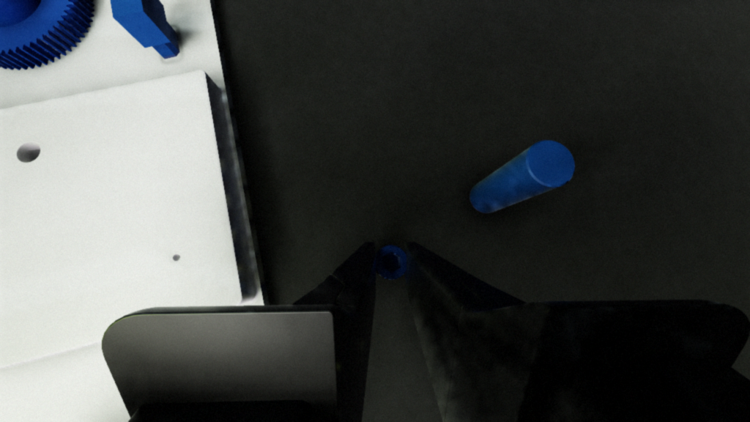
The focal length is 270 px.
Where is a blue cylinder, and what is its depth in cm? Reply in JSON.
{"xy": [551, 157], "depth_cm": 8.7}
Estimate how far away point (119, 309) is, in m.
0.10
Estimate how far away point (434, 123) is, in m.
0.14
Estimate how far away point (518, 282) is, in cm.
12.8
